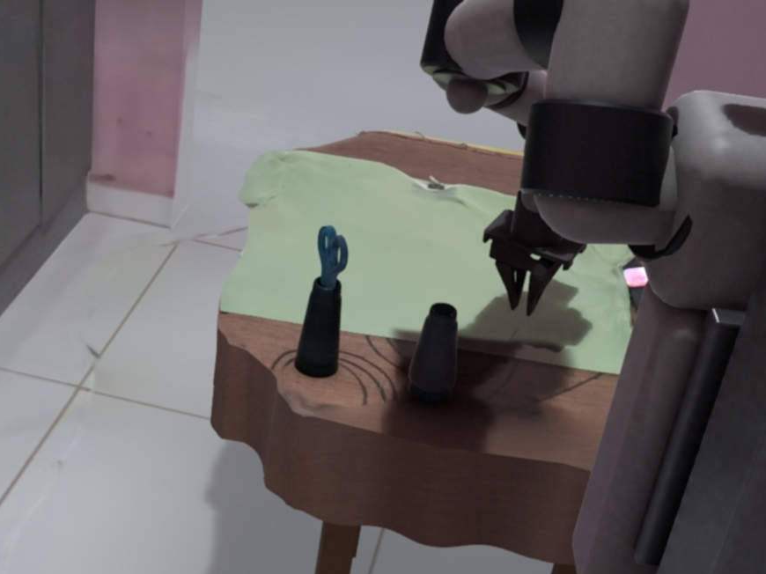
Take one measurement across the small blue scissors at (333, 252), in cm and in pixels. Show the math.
Actual size ≈ 6.5 cm
Endpoints: (333, 226), (333, 288)
Size in the image = 288 − 226 = 62 px
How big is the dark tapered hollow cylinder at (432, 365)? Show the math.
Actual size ≈ 10.9 cm
Endpoints: (430, 403), (436, 303)
Size in the image = √((436 − 430)² + (403 − 303)²) = 100 px
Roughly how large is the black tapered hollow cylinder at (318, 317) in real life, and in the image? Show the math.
Actual size ≈ 10.5 cm
Endpoints: (315, 378), (320, 279)
Size in the image = √((320 − 315)² + (378 − 279)²) = 99 px
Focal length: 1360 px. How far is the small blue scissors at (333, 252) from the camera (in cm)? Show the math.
Depth = focal length × actual size ÷ size in the image = 1360 × 6.5 ÷ 62 = 142.6 cm
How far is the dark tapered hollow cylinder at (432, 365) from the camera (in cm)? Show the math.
Depth = focal length × actual size ÷ size in the image = 1360 × 10.9 ÷ 100 = 148.2 cm
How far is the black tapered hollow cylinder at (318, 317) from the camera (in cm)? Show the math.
Depth = focal length × actual size ÷ size in the image = 1360 × 10.5 ÷ 99 = 144.2 cm
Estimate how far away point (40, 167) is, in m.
2.576
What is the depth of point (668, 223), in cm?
90.5
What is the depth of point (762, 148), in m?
0.878
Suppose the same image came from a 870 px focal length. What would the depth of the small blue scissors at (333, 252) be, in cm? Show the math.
Depth = focal length × actual size ÷ size in the image = 870 × 6.5 ÷ 62 = 91.2 cm
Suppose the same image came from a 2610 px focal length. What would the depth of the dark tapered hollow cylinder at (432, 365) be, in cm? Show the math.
Depth = focal length × actual size ÷ size in the image = 2610 × 10.9 ÷ 100 = 284.5 cm
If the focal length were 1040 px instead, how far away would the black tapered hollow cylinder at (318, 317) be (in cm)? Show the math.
Depth = focal length × actual size ÷ size in the image = 1040 × 10.5 ÷ 99 = 110.3 cm
